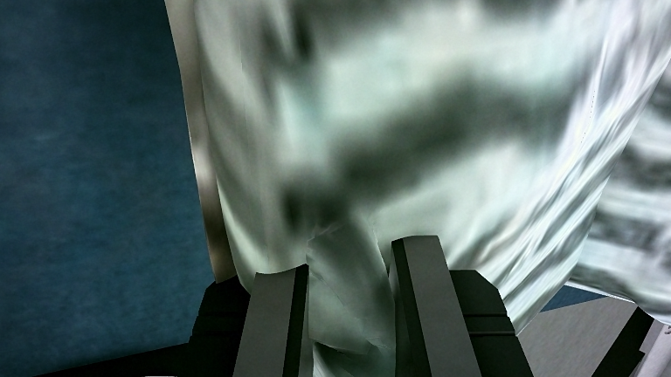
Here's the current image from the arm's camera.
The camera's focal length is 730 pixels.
Q1. Now determine: the point at (x=252, y=115) or the point at (x=6, y=51), which is farther from the camera?
[A] the point at (x=6, y=51)
[B] the point at (x=252, y=115)
A1. [A]

Q2. Which of the point at (x=280, y=36) or the point at (x=104, y=85) is the shorter distance from the camera?
[A] the point at (x=280, y=36)
[B] the point at (x=104, y=85)
A2. [A]

Q3. What's the camera depth reading for the point at (x=151, y=151)?
[A] 30.2 cm
[B] 318.7 cm
[C] 145.3 cm
[D] 66.2 cm
A3. [A]

